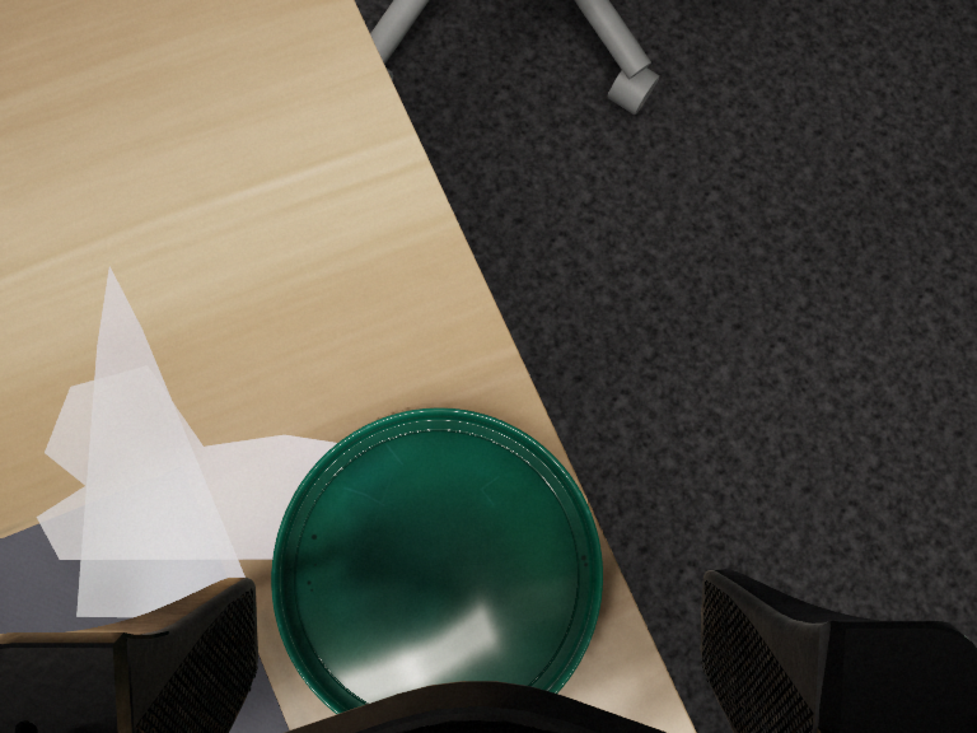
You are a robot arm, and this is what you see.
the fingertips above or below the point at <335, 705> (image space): above
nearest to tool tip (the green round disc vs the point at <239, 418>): green round disc
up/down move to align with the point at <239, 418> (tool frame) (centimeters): 3.6 up
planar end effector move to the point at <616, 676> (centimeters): 3.7 right and 3.2 down
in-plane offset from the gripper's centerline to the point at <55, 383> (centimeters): 11.8 left and 4.6 up
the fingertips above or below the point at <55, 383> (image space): below
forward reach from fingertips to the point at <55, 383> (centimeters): 5.3
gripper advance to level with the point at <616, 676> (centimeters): 3.7
